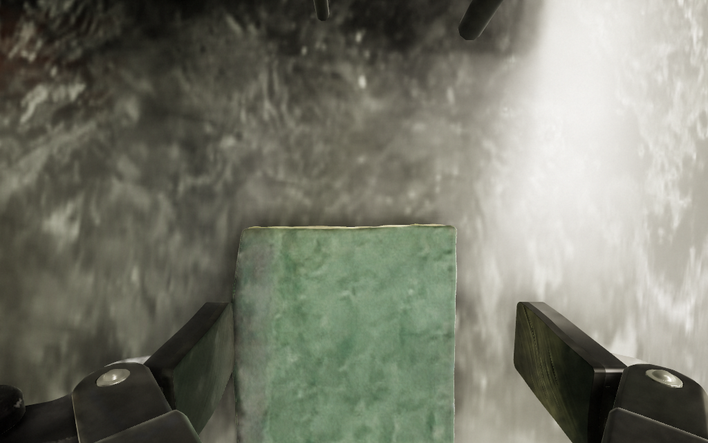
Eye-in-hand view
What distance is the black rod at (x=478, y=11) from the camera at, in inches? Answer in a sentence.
The distance from the camera to the black rod at (x=478, y=11) is 4.4 in.
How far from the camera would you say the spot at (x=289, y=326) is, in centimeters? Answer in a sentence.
In this image, the depth of the spot at (x=289, y=326) is roughly 11.7 cm.
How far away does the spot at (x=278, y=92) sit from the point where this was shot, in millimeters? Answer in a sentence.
The distance between the lens and the spot at (x=278, y=92) is 138 mm.
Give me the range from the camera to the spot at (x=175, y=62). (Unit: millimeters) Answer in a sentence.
Measured from the camera, the spot at (x=175, y=62) is 138 mm away.
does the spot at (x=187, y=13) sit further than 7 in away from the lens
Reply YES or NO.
NO.
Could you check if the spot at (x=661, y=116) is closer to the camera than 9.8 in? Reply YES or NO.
YES.
